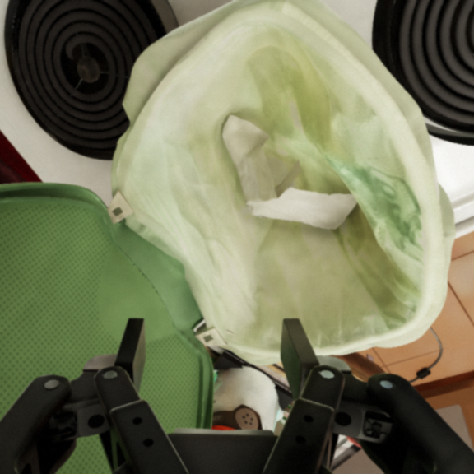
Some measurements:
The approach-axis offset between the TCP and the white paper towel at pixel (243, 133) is 10.2 inches.
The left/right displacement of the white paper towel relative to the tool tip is 1.5 inches right.
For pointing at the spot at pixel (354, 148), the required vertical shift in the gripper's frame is up.
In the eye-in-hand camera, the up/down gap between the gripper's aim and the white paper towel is 3.1 inches up.
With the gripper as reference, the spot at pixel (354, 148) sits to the right.
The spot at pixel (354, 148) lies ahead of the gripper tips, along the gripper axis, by 5.7 inches.
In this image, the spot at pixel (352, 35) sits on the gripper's right.
